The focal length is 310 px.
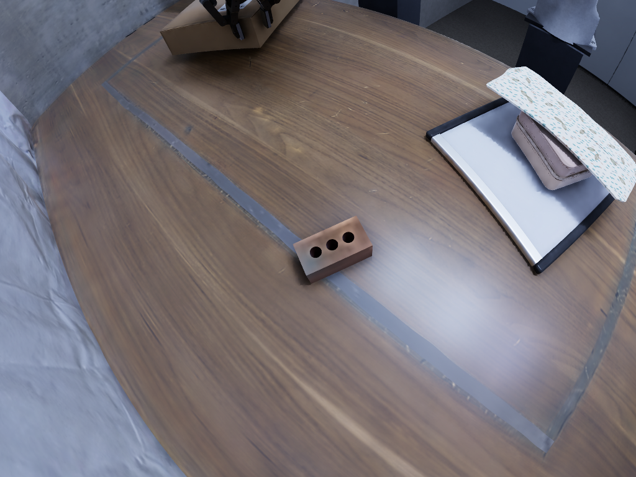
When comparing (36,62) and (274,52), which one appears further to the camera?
(36,62)

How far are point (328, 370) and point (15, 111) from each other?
3.318 feet

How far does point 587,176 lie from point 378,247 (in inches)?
11.70

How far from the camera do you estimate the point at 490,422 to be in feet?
0.75

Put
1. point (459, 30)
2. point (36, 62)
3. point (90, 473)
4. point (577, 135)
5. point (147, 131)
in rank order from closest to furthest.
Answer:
point (90, 473) < point (577, 135) < point (147, 131) < point (36, 62) < point (459, 30)

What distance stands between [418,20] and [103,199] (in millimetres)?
1004

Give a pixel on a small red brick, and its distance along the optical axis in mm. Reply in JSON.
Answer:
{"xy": [351, 235], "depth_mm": 303}

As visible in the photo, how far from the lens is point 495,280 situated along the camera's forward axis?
0.28 m

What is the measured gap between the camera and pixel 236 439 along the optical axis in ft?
0.84

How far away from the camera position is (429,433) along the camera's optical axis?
9.31 inches

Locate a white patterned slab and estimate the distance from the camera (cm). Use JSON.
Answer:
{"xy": [581, 138], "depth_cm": 25.2}

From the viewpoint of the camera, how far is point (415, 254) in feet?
1.01

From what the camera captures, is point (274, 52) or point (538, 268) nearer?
point (538, 268)

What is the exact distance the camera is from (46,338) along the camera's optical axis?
232 mm

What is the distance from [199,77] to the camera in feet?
1.63

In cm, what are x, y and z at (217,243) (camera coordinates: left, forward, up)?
(11.5, 34.7, -0.5)

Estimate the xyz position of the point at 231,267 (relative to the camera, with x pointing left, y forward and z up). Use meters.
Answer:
(0.095, 0.332, -0.032)

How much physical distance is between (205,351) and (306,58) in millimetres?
465

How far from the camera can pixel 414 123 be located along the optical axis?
1.236 feet
